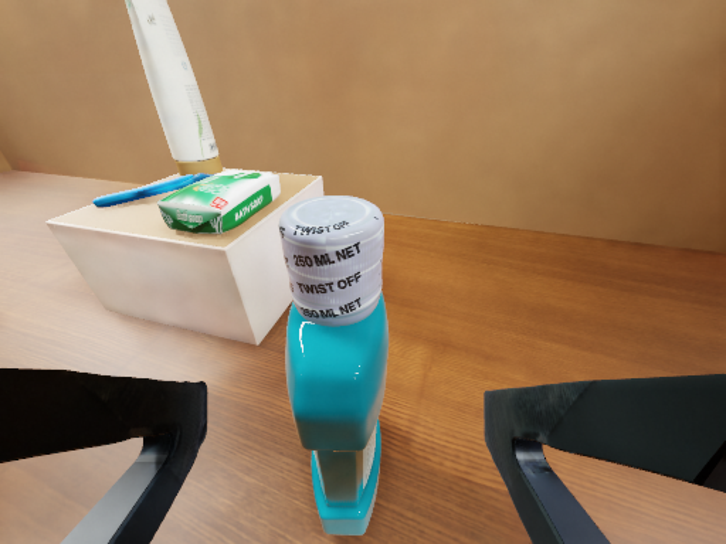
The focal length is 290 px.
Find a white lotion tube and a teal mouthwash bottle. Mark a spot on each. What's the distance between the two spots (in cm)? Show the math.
White lotion tube: pixel (187, 114), depth: about 29.5 cm
Teal mouthwash bottle: pixel (331, 405), depth: about 8.5 cm
Gap across the image: about 26.3 cm
Depth gap = 29.5 - 8.5 = 21.0 cm
Total distance = sqrt(gap across the image^2 + depth gap^2) = sqrt(26.3^2 + 21.0^2) = 33.7 cm
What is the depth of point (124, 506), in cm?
5.1
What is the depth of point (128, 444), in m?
0.196
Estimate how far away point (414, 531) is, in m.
0.158
